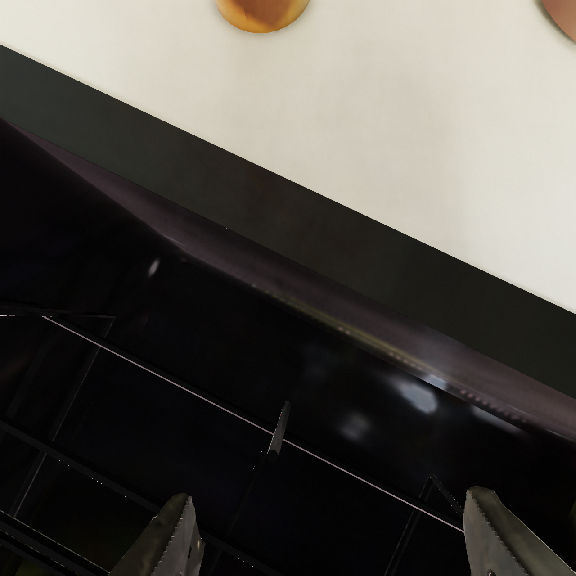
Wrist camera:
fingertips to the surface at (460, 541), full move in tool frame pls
In the end effector's own frame, reaching the surface at (460, 541) takes a move of 4.1 inches to the right, 7.3 inches down and 4.6 inches forward.
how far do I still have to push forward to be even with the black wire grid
0.9 inches ahead.
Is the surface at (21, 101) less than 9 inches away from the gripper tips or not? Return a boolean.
True
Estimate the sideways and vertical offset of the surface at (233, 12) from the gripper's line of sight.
The move is 1.1 inches to the left and 4.2 inches up.
